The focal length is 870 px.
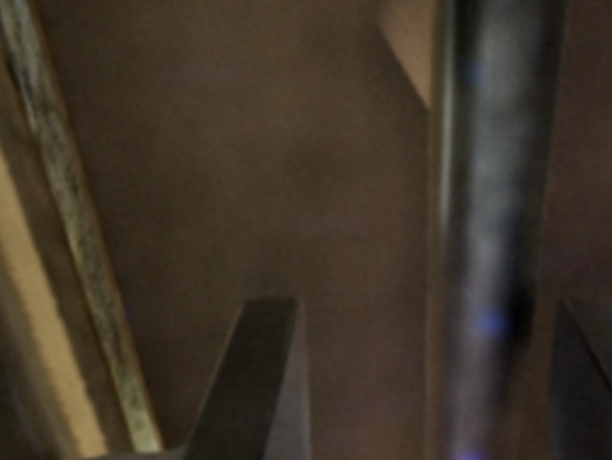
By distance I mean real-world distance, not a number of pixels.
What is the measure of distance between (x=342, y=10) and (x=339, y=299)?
4.6cm

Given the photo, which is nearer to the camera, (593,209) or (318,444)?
(593,209)

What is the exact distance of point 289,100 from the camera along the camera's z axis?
0.108 meters

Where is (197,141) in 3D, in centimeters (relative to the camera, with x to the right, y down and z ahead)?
(-1.3, -1.1, 10.9)

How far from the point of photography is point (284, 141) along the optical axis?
11.2 centimetres

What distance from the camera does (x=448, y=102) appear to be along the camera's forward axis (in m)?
0.075

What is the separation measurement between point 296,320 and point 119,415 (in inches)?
2.68

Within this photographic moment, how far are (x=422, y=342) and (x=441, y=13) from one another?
0.078 metres

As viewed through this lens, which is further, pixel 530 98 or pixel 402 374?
pixel 402 374

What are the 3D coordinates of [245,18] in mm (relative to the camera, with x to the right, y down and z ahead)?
(-7, -24, 100)

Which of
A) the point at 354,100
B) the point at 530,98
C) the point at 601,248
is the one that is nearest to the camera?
the point at 530,98

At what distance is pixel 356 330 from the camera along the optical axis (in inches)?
5.32

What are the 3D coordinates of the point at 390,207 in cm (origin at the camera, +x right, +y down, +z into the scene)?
(1.2, -0.3, 12.1)

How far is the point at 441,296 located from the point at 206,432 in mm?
31

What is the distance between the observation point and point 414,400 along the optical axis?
0.487ft

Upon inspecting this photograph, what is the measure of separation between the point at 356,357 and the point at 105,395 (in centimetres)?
3.9

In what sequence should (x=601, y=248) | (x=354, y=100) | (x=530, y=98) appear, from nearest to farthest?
(x=530, y=98), (x=354, y=100), (x=601, y=248)

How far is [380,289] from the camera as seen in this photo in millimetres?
131

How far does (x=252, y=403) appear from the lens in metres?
0.074

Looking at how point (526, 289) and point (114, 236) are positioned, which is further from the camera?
point (114, 236)

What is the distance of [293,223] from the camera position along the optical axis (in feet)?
0.394

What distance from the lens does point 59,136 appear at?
1.247ft

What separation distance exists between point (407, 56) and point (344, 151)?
2.6 cm
